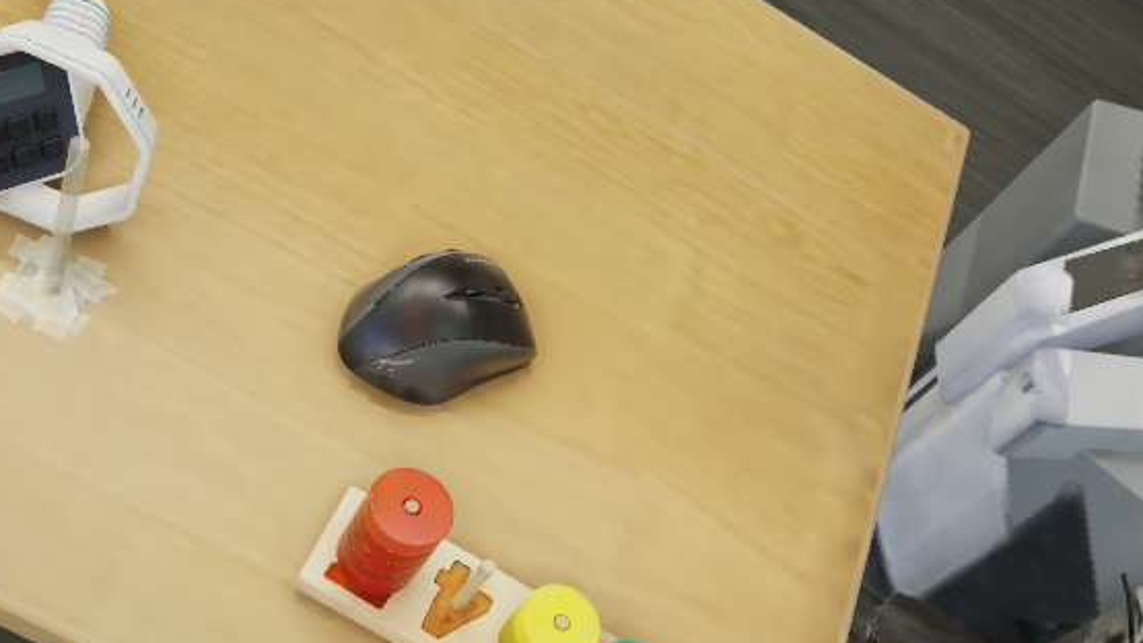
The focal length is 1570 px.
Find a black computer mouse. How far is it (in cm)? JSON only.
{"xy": [439, 308], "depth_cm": 74.3}
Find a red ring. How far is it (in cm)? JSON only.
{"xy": [429, 516], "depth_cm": 65.8}
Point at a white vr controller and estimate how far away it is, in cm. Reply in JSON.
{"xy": [9, 95], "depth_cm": 68.6}
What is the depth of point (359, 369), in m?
0.740
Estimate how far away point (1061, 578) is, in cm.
165.9
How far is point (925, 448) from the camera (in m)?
1.623
